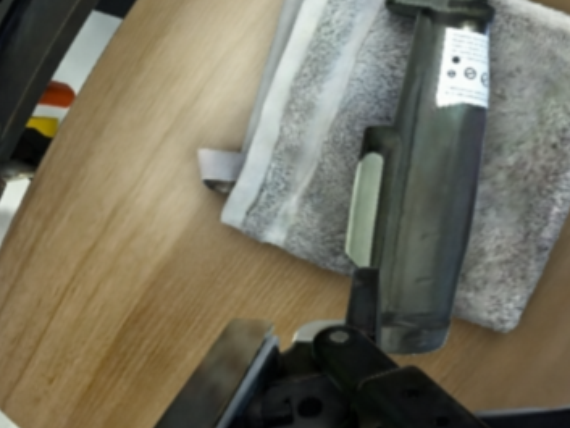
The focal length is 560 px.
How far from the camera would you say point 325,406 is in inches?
4.60

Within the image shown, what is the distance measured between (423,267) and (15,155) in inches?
12.24

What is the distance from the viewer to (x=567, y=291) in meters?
0.294

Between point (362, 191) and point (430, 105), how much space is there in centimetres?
4.9

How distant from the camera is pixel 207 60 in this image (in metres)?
0.313

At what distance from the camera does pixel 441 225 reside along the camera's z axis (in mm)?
243

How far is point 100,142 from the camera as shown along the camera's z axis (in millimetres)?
337

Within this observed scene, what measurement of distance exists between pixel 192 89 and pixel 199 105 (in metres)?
0.010

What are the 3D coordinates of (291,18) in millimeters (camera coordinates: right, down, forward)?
(1, -106, 295)

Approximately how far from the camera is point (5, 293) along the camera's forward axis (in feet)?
1.232

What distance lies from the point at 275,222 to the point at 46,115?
3.294ft

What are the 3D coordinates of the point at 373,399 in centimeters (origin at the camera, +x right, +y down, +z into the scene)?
(1.4, 3.2, 9.2)

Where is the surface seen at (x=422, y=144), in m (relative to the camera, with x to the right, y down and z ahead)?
(0.060, -0.030, 0.240)

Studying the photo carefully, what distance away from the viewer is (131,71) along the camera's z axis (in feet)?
1.065

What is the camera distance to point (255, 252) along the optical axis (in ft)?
1.075

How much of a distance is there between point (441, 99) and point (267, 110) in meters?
0.095

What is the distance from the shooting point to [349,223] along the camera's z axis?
0.260m
